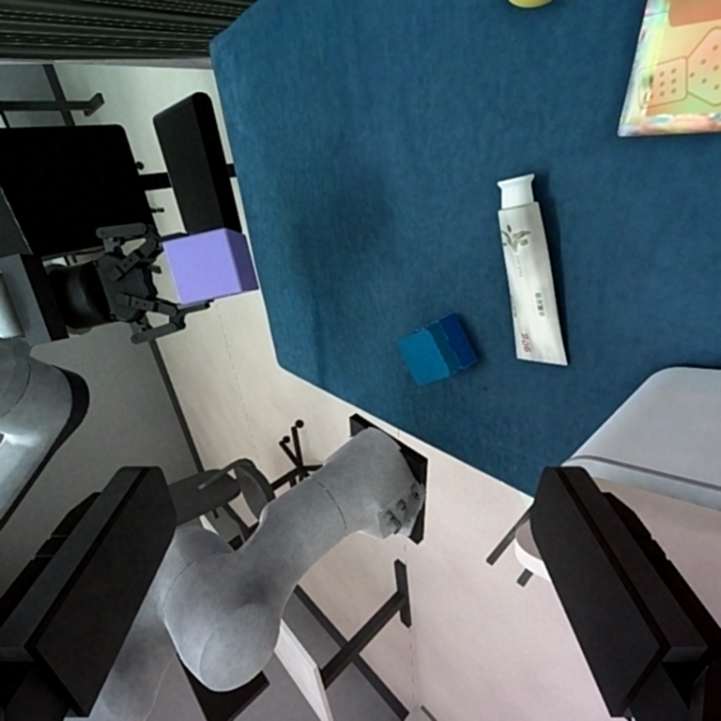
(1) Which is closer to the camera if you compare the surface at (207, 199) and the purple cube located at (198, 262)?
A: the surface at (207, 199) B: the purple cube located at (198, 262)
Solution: B
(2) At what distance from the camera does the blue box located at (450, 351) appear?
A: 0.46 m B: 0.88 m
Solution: A
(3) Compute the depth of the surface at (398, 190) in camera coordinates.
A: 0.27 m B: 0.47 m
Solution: B
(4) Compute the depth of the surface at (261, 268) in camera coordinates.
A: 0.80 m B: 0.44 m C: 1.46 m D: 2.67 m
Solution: A
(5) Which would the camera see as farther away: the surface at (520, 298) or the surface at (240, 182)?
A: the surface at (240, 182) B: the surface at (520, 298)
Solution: A
